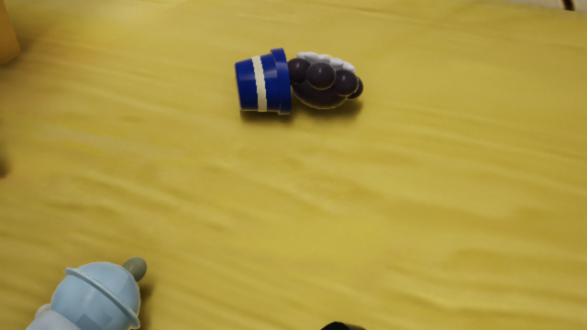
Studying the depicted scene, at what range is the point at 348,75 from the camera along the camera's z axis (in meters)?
0.20

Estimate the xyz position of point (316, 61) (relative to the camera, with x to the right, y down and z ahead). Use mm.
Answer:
(8, -37, 207)

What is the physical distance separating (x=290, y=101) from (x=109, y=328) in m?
0.10

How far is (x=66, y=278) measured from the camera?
0.14 meters

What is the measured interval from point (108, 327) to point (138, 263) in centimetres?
2.0

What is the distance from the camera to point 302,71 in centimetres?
20.2

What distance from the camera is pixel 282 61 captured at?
20.1 centimetres

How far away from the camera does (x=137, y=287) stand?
0.469ft

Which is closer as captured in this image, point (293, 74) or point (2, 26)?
point (293, 74)

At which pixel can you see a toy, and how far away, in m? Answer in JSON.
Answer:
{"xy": [316, 80], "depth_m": 0.199}

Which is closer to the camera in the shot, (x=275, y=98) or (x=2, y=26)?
(x=275, y=98)

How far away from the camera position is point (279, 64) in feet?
0.66

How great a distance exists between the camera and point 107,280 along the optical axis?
5.37 inches

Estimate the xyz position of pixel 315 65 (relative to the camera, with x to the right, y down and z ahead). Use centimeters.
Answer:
(0.7, -3.4, 19.9)

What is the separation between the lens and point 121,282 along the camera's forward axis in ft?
0.45

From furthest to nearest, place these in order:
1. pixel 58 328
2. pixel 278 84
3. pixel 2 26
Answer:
1. pixel 2 26
2. pixel 278 84
3. pixel 58 328
